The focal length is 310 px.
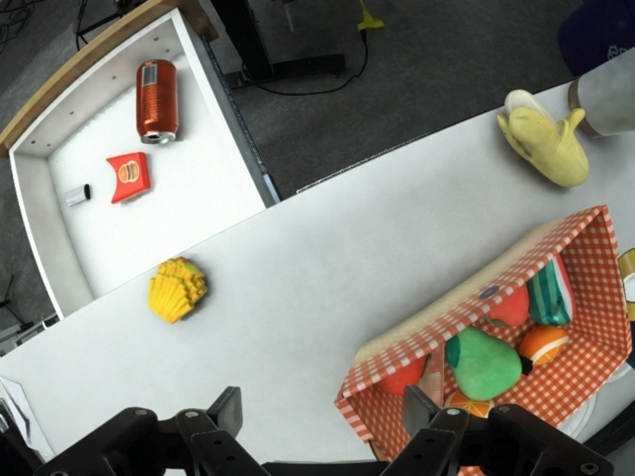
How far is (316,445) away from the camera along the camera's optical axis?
0.30 metres

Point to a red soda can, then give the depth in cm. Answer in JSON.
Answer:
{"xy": [155, 101], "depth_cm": 36.1}

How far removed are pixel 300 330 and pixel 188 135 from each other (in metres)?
0.34

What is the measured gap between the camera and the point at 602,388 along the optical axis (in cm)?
29.1

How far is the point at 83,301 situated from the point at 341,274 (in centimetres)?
45.5

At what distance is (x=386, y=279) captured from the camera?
10.99 inches

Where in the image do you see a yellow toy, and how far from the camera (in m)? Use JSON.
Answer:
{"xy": [173, 289], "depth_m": 0.256}

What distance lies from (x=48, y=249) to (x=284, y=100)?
3.153ft

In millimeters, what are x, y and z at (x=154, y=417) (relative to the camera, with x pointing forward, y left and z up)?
(85, 57, -63)

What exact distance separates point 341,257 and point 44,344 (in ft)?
1.40

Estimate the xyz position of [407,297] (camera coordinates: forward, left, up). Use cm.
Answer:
(28.0, -8.5, -5.6)

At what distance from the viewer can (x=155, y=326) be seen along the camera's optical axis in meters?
0.29

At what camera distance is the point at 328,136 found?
1.11 metres

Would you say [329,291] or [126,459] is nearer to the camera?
[126,459]

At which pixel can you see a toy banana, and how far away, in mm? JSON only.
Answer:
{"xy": [540, 138], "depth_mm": 208}

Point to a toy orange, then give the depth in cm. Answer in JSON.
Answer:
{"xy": [538, 342], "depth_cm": 23.9}

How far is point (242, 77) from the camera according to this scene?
1.01 m

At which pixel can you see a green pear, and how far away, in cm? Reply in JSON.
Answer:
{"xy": [475, 376], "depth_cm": 23.1}

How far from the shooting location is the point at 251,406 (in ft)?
0.97

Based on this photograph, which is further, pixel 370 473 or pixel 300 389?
pixel 300 389

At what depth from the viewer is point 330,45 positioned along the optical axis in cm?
107.5

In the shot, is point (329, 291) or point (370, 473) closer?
point (370, 473)
